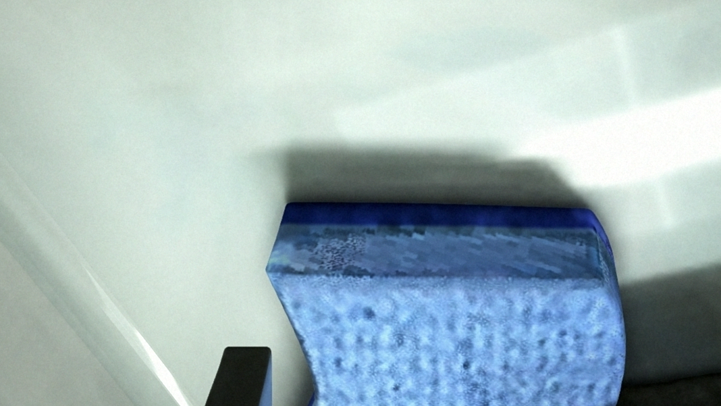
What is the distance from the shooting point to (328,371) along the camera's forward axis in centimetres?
20.4

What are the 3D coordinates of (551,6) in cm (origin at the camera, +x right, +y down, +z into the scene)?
(3.5, -3.6, 18.8)

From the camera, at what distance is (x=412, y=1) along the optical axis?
0.624 ft

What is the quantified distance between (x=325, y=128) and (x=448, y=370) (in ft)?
0.18

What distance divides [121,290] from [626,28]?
12.2cm

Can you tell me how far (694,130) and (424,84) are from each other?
0.05 meters

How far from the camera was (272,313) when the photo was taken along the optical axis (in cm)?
23.0

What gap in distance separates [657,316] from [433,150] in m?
0.06

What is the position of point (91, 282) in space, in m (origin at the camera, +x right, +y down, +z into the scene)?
(-0.060, 0.018, 0.229)

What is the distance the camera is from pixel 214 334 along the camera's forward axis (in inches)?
9.22

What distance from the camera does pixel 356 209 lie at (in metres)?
0.21

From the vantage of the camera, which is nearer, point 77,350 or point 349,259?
point 349,259

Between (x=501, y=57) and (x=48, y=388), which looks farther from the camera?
(x=48, y=388)

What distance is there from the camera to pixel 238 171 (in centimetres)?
21.2

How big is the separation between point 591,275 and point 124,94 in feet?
0.32

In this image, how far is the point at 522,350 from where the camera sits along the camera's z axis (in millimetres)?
198

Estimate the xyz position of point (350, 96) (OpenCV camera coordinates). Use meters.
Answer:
(-0.002, -0.021, 0.201)

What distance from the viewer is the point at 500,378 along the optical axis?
0.20 m

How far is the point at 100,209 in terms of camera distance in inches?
8.62
